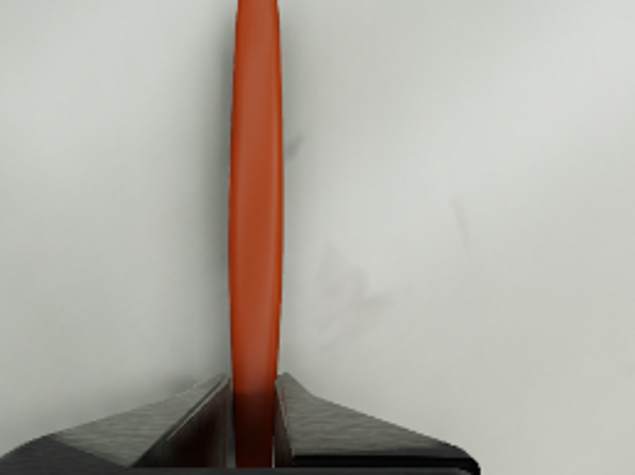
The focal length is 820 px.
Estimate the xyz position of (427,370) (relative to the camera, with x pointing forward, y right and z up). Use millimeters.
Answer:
(181, 24, -30)

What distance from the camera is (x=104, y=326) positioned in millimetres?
177

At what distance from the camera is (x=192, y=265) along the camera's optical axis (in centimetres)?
17.8

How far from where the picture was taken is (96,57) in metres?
0.176

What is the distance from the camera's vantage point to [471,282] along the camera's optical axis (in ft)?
0.595

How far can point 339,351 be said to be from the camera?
180 millimetres

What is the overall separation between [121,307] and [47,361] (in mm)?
20

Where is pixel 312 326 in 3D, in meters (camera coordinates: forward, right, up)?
(0.180, -0.001, -0.020)

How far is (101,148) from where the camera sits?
17.7 cm

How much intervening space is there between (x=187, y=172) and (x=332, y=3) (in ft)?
0.158

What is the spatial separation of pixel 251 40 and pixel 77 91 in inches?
1.64

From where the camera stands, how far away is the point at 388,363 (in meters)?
0.181

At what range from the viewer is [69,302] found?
0.580 feet

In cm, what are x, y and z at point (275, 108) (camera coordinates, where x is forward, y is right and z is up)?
(16.3, -0.8, 2.5)

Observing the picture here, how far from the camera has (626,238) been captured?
183 mm
